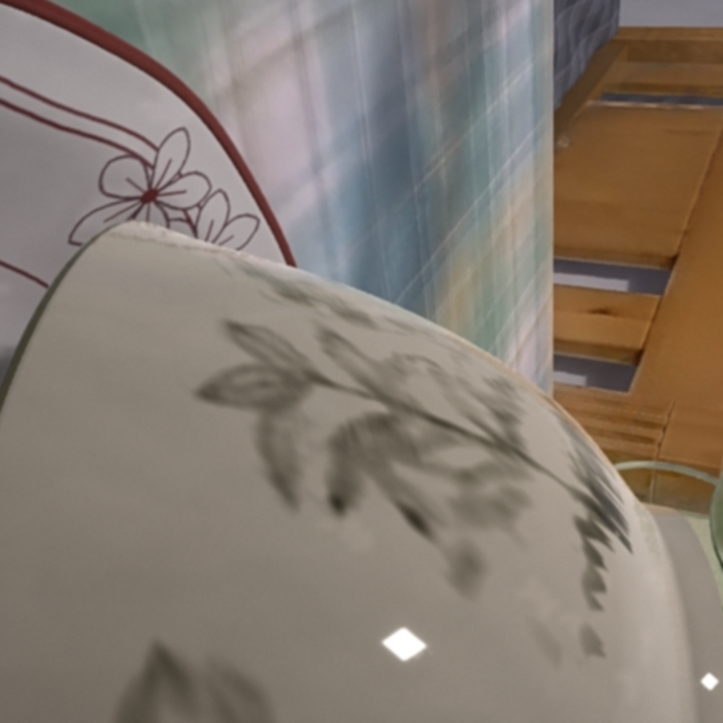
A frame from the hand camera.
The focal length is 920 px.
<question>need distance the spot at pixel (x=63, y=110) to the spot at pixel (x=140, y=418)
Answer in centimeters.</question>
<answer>6.7 cm</answer>
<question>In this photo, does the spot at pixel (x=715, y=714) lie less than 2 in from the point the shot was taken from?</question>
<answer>No</answer>
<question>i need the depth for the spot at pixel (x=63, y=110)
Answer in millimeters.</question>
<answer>131 mm</answer>
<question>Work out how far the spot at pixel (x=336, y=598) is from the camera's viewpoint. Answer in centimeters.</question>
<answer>7.6 cm</answer>
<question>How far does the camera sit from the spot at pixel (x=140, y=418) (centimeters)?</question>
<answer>8.1 cm</answer>
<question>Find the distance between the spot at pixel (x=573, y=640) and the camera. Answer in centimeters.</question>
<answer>8.5 cm</answer>
